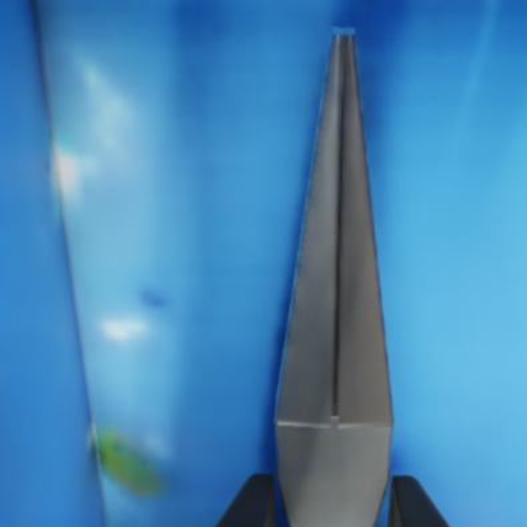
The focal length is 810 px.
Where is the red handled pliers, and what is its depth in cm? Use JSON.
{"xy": [331, 495], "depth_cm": 10.7}
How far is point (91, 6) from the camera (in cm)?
10.1
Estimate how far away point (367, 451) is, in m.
0.10
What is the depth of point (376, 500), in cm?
10.7
